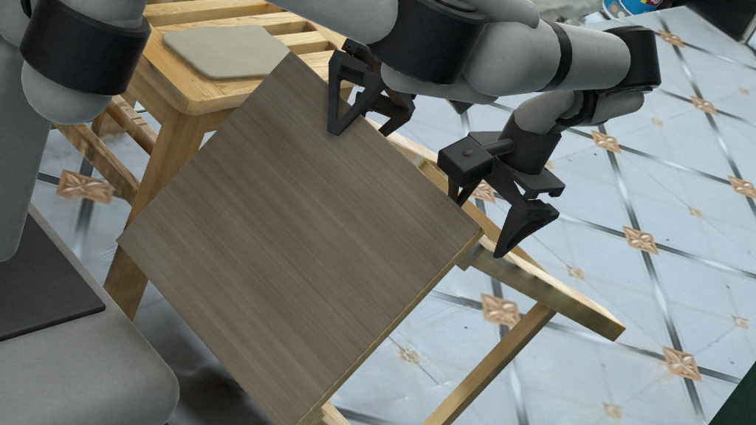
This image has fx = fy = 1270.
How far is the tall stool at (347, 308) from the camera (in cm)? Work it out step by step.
Physical size ~ 29.1 cm
Opposite edges: (258, 406), (450, 197)
Size in pixels = sqrt((450 - 258)**2 + (406 - 197)**2) = 284 px
Depth = focal length * physical size / size in pixels = 1270 * 29.1 / 284 = 130.1 cm
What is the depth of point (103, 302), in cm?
146.9
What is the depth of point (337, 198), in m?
1.337
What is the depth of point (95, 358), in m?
1.404
